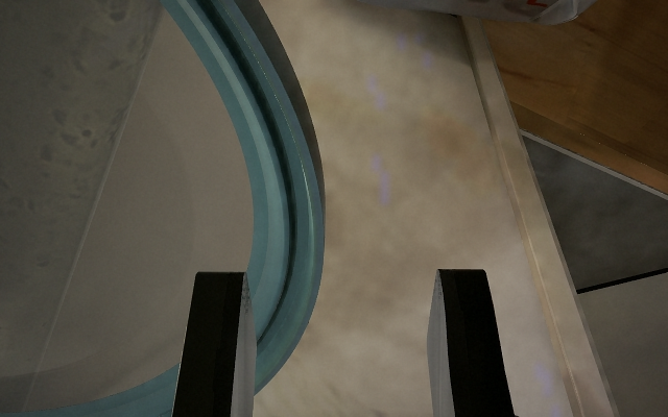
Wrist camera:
camera range to pixel (620,13) ... 1.052 metres
camera range to pixel (493,105) ... 0.775 metres
camera range to pixel (196,43) ... 0.137 metres
camera range to pixel (649,16) ... 1.056 metres
camera range to pixel (387,335) ... 0.452 metres
camera range to pixel (568,329) ... 0.536 metres
sensor-to-pixel (241,46) distance ... 0.131 metres
